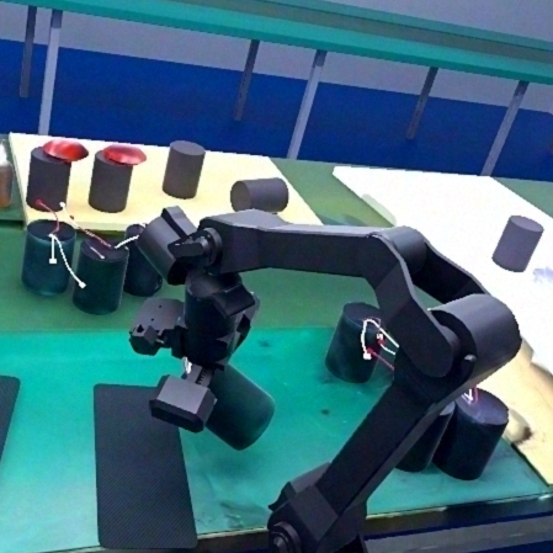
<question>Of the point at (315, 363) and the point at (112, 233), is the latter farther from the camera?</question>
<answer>Yes.</answer>
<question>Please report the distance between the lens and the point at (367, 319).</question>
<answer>1.11m.</answer>
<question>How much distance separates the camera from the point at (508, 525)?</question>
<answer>1.78m.</answer>
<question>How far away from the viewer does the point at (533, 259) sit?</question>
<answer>1.69m.</answer>
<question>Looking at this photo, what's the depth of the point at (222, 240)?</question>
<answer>0.69m.</answer>
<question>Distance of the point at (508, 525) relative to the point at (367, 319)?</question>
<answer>0.93m.</answer>
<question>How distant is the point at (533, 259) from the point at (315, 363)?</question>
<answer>0.75m.</answer>
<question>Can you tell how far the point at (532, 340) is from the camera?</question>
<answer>1.31m.</answer>
